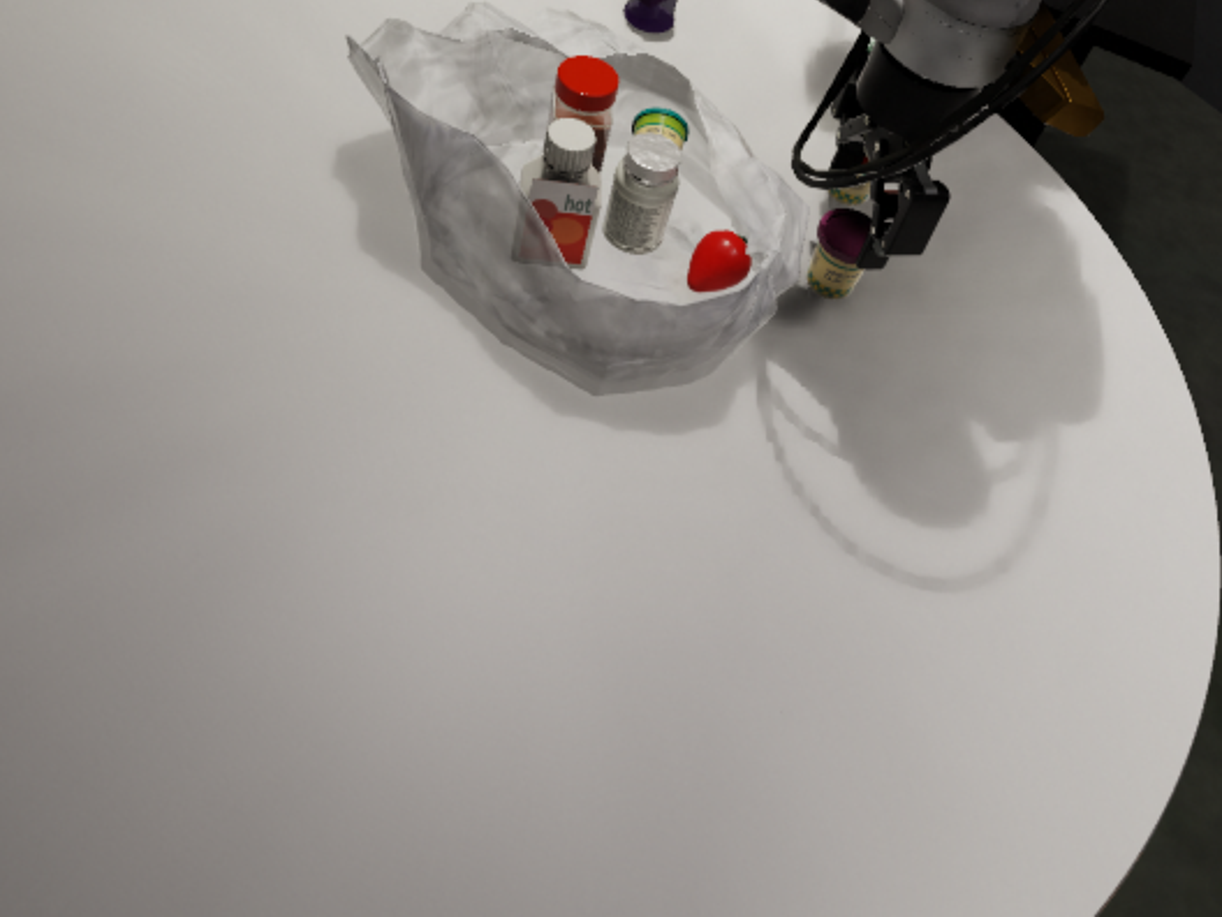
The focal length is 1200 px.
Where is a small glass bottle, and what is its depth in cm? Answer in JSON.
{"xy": [642, 228], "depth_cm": 86.5}
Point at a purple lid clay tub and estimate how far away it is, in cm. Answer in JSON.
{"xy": [822, 267], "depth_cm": 89.3}
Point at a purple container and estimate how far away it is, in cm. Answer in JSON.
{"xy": [663, 10], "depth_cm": 104.4}
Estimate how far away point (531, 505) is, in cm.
74.2
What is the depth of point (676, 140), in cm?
92.7
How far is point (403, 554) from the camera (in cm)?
70.1
